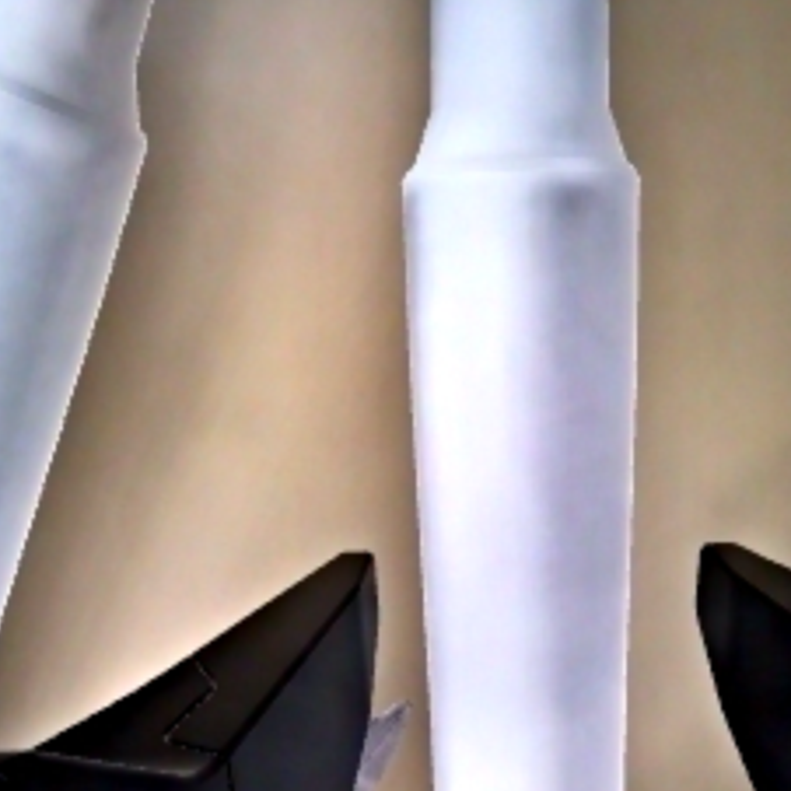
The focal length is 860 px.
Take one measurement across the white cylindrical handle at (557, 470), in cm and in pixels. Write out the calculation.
Actual size: about 2.9 cm
Edge pixels: (417, 470), (633, 470)
Apparent size = 633 - 417 = 216 px
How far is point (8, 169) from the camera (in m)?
0.101
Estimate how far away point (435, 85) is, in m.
0.110
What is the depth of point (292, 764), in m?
0.075
